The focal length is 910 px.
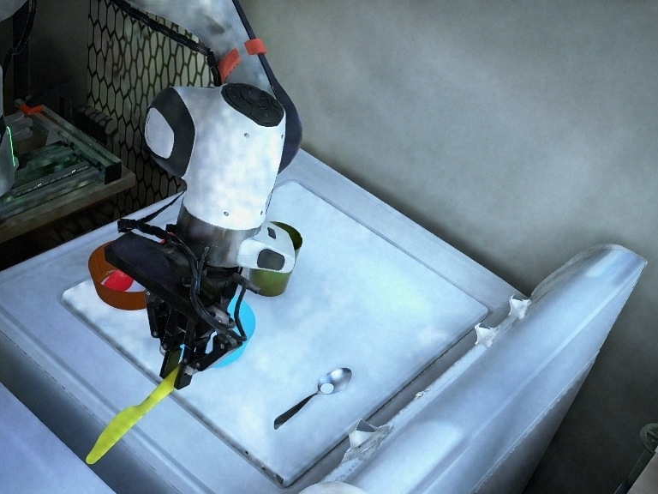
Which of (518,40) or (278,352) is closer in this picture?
(278,352)

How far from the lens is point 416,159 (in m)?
1.640

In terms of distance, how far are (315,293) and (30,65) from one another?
1.291 meters

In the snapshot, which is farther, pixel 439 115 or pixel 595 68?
pixel 439 115

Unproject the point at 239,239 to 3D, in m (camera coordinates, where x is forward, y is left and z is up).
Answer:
(0.949, 0.093, 0.008)

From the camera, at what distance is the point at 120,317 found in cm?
128.0

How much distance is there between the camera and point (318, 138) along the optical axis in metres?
1.778

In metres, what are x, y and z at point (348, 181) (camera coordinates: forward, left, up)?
(1.672, -0.036, 0.120)

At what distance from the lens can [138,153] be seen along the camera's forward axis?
6.765ft

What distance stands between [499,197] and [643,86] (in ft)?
1.077

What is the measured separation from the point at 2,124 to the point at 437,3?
73.8 centimetres

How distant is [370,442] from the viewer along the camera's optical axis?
1.033 m

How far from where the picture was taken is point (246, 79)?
106.1 centimetres

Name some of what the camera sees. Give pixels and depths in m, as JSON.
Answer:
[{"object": "spoon", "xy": [341, 377], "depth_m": 1.262}]

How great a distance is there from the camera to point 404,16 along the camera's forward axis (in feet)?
5.055

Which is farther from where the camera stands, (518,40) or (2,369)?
(518,40)

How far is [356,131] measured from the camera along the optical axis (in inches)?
67.20

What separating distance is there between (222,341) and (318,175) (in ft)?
2.369
